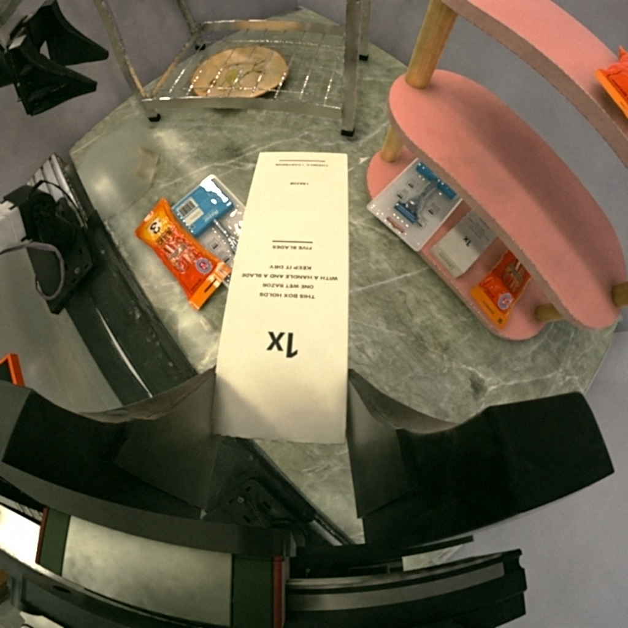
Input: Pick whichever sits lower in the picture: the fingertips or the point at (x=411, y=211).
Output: the fingertips
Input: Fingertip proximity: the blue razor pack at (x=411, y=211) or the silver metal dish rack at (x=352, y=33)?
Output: the blue razor pack
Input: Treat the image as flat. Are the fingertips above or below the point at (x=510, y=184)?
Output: below
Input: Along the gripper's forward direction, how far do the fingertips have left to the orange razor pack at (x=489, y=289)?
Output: around 22.8 cm
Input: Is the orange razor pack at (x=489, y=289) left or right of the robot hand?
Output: right
